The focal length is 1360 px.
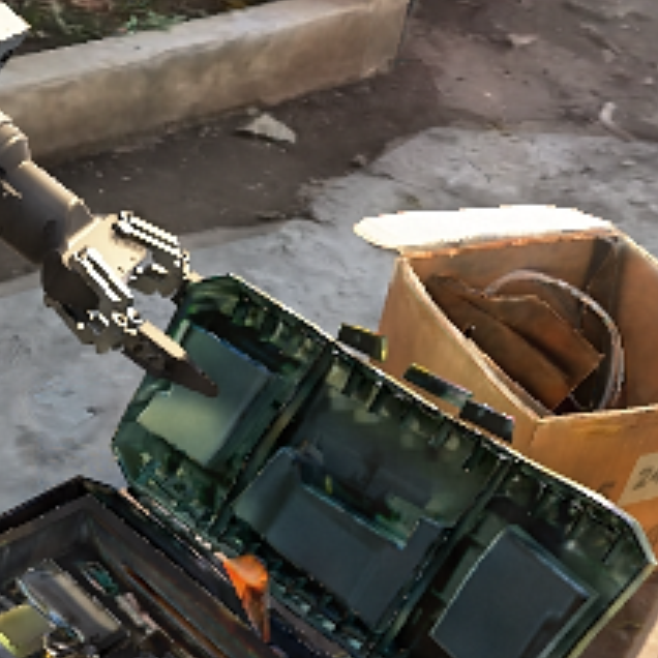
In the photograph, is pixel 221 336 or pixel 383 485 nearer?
pixel 383 485

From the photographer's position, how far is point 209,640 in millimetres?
781

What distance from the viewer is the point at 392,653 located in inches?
30.21

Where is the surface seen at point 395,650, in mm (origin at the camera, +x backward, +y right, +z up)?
(-768, 38, -183)

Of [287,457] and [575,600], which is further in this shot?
[287,457]

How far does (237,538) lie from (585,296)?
1.168ft

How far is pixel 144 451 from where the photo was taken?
870 mm

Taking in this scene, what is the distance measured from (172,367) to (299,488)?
102mm

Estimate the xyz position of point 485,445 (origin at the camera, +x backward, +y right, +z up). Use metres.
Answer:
(-0.747, 0.086, -0.064)

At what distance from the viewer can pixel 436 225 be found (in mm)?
1020

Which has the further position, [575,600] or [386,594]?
[386,594]

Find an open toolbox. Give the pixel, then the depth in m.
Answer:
(423, 538), 0.747 m

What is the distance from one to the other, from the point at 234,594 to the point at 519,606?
17.5cm

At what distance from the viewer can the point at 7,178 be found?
2.632 ft

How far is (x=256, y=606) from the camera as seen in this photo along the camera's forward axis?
0.746 m

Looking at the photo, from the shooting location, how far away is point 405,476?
77.9 cm

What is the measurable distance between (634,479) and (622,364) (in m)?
0.160

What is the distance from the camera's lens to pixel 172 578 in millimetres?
798
